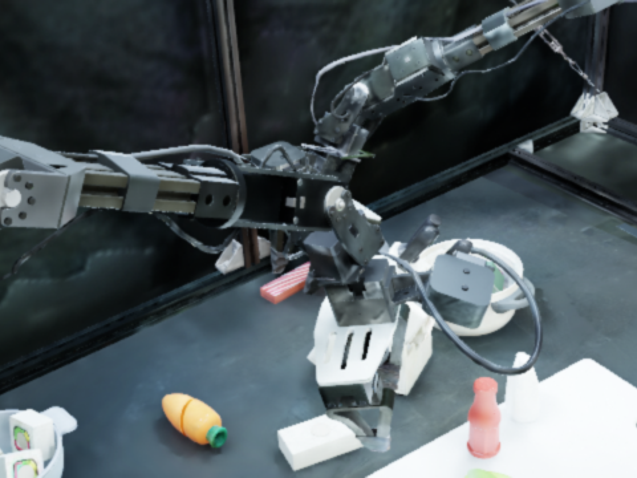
The camera is separated from the orange carrot at (x=195, y=424) by 40.3 inches.
Of the red striped block at (x=291, y=284) and the red bottle at (x=479, y=410), the one with the larger depth is the red striped block.
The depth of the white bottle at (x=526, y=413) is 40.2 inches.
From the viewpoint of this photo, the spot at (x=157, y=452) is 40.8 inches away.
